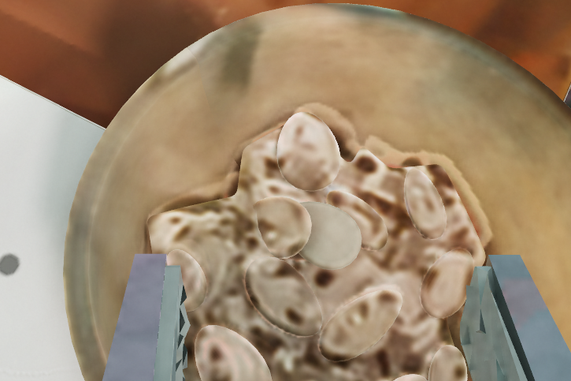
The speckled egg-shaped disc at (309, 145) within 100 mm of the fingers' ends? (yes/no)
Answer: Yes.
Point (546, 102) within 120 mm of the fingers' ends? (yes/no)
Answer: Yes.
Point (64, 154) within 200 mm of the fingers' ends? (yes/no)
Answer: Yes.
